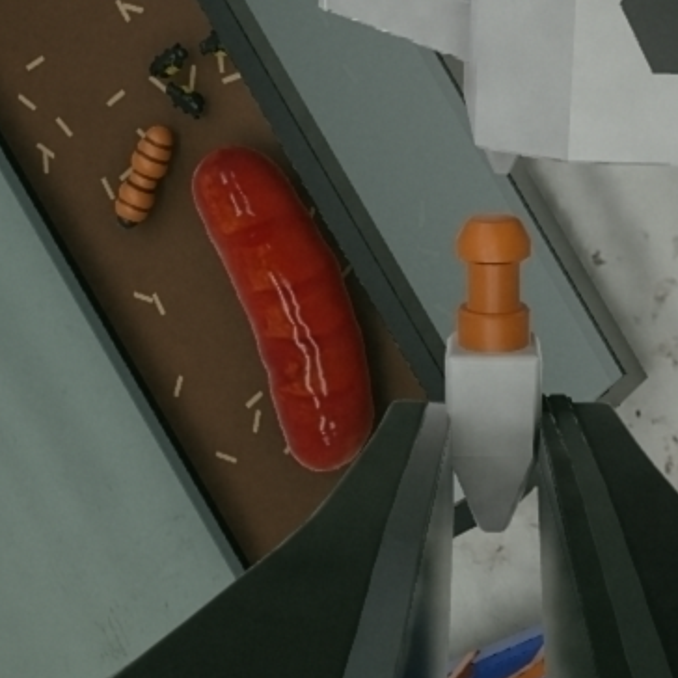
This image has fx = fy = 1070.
> Which one is closer to the lens, the white tapered peg @ (500, 356) or the grub @ (151, 155), in this image?
The white tapered peg
> The red sausage @ (326, 397) — how wide is it in reality? Roughly is fine.
Roughly 3 cm
> How far is the red sausage @ (326, 397) from where the picture was taken? Roughly is fine.
Roughly 29 cm
> In the real world, how long is the white tapered peg @ (500, 356)? Roughly is fine.
Roughly 3 cm
> Looking at this picture, how long is the red sausage @ (326, 397)? Roughly is fine.
Roughly 9 cm
